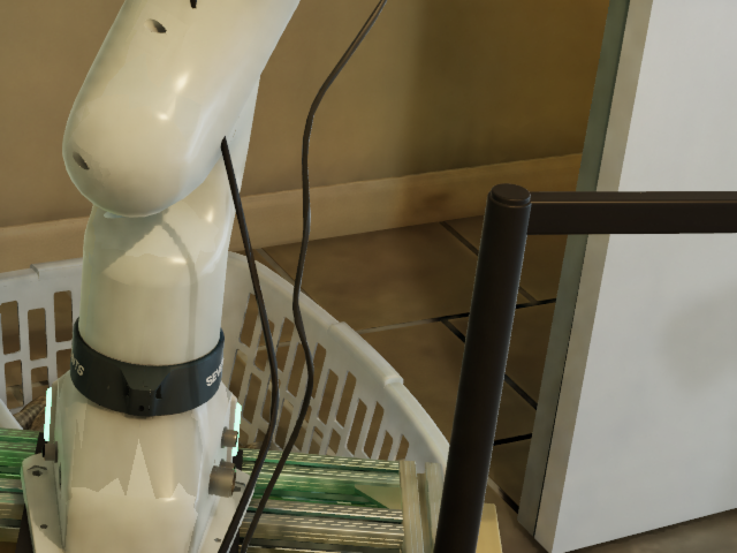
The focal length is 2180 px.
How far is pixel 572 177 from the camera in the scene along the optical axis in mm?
3353

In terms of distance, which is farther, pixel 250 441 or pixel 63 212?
pixel 63 212

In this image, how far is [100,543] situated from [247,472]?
20.9cm

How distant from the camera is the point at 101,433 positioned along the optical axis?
1.65m

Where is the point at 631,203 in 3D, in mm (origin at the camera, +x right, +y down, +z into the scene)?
(173, -48, 1431)

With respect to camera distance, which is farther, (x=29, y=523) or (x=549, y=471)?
(x=549, y=471)

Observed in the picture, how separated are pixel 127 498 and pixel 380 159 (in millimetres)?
1579

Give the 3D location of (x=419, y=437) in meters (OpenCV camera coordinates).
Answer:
(0.052, 0.163, 2.216)

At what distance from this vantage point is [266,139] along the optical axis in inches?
119.94

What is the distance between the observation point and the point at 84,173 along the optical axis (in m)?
1.52

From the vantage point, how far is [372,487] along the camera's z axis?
1.82 meters

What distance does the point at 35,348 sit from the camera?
2.79m

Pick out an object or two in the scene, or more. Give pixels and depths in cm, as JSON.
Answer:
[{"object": "white laundry basket", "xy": [359, 363], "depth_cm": 233.5}, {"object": "door", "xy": [541, 424], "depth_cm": 245.5}]

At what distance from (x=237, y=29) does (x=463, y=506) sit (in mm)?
367

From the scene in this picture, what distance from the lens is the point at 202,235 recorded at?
1.65m

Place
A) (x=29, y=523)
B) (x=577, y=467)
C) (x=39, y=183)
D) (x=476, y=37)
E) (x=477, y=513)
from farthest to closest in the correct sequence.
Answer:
1. (x=476, y=37)
2. (x=39, y=183)
3. (x=577, y=467)
4. (x=29, y=523)
5. (x=477, y=513)

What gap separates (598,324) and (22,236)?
0.92 meters

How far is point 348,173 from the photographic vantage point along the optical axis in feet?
10.32
